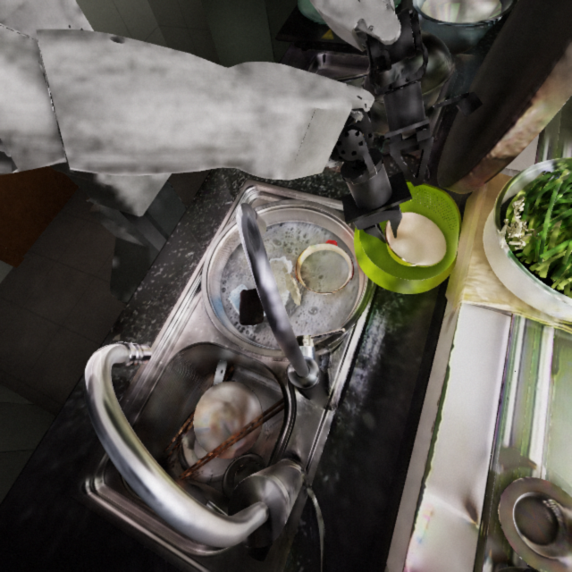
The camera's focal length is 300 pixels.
**Question:** i need the depth for pixel [344, 22]
Tell me briefly.
**Answer:** Roughly 44.4 cm.

**Question:** i need the depth for pixel [316, 285]
Tell me briefly.
**Answer:** Roughly 64.5 cm.

**Question:** i need the depth for the cable at [323, 549]
Tell me briefly.
**Answer:** Roughly 40.6 cm.

